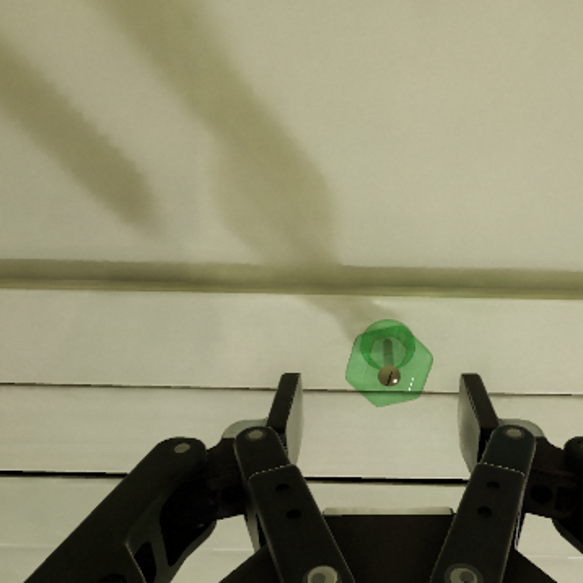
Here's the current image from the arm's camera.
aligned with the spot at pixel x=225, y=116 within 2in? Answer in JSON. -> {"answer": false}
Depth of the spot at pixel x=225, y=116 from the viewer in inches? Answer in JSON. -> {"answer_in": 7}
